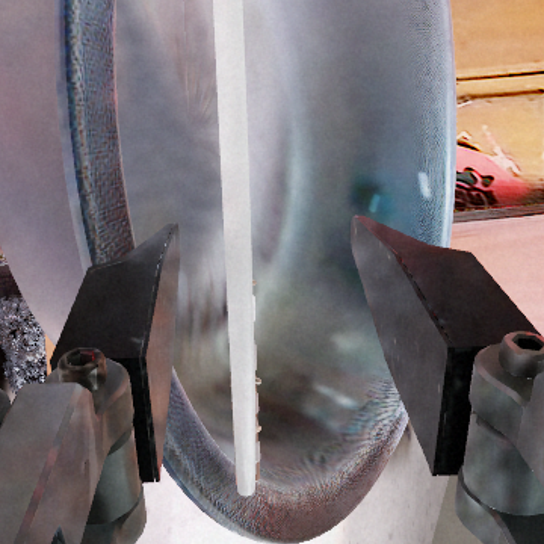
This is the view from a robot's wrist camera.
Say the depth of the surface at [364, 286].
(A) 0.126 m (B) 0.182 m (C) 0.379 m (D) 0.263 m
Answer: (A)
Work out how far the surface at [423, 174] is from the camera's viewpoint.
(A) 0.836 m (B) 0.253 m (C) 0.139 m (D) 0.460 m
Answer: (D)
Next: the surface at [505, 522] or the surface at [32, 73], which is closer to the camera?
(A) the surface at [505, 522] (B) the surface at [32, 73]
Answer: (A)
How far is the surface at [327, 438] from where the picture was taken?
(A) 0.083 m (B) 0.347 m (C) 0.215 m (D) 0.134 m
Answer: (B)
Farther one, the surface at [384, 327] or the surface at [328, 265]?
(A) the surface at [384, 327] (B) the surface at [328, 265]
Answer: (B)
